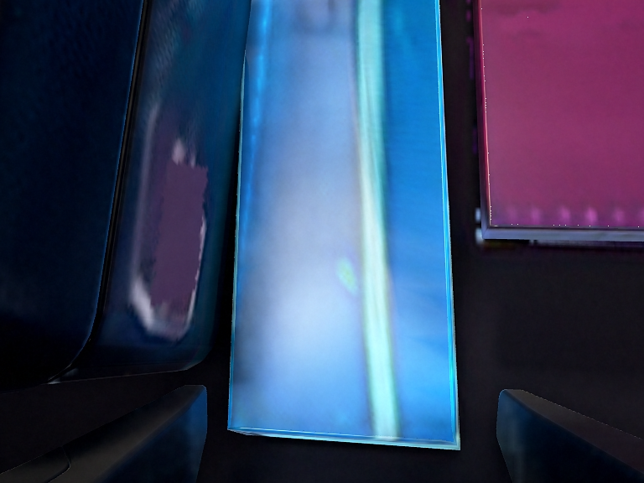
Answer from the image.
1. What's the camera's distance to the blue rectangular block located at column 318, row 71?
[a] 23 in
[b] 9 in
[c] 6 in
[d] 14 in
[c] 6 in
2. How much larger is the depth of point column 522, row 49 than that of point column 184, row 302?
1 in
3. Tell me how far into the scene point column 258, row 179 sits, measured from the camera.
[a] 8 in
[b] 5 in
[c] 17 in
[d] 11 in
[b] 5 in
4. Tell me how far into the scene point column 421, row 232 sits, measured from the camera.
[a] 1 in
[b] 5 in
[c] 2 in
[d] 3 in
[b] 5 in
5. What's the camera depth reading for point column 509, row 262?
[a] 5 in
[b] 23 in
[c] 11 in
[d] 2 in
[a] 5 in
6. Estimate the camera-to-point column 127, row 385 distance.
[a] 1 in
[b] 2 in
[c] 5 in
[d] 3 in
[c] 5 in
